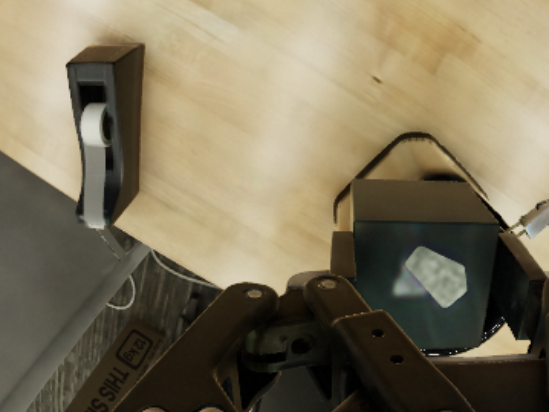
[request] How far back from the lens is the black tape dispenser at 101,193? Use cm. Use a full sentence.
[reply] The black tape dispenser at 101,193 has a depth from the camera of 40.4cm.
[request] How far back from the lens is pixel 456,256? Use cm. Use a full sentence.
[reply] Pixel 456,256 has a depth from the camera of 15.3cm.
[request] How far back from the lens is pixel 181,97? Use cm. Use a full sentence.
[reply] Pixel 181,97 has a depth from the camera of 42.9cm.
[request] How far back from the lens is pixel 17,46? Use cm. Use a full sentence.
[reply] Pixel 17,46 has a depth from the camera of 43.1cm.
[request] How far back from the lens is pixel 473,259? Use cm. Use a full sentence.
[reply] Pixel 473,259 has a depth from the camera of 15.2cm.
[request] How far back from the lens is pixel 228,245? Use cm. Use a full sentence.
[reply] Pixel 228,245 has a depth from the camera of 47.0cm.
